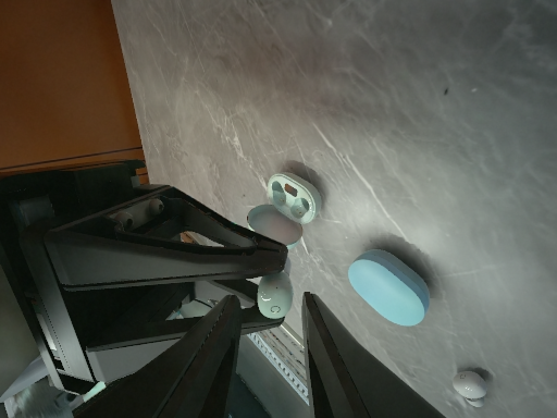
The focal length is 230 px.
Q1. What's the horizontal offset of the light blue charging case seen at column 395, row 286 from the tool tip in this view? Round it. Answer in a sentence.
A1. Taken left-right from the claw, the light blue charging case seen at column 395, row 286 is located 9 centimeters to the right.

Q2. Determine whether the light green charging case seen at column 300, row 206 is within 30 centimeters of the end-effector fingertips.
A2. Yes

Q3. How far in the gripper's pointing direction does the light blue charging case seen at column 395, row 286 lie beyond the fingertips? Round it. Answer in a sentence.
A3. Counting only the direction the gripper points, the light blue charging case seen at column 395, row 286 is ahead of the jaw tips by 7 centimeters.

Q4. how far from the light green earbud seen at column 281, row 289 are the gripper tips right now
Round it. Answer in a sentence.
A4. The straight-line distance between the gripper tips and the light green earbud seen at column 281, row 289 is 1 centimeter.

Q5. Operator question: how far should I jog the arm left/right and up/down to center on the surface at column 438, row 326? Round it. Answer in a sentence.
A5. For the TCP to aim directly at the surface at column 438, row 326, the required in-plane correction is 13 centimeters to the right and 8 centimeters down.

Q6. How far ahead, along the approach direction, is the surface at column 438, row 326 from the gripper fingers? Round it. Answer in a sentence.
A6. The gripper's remaining advance to be level with the surface at column 438, row 326 is 7 centimeters.

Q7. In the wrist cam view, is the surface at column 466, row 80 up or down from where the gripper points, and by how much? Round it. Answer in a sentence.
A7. On the wrist cam picture, the surface at column 466, row 80 is away from where the fingers aim, vertically, by 9 centimeters up.

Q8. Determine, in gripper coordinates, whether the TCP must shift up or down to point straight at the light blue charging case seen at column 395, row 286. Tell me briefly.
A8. The gripper should go down.

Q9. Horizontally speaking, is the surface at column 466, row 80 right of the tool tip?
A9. Yes

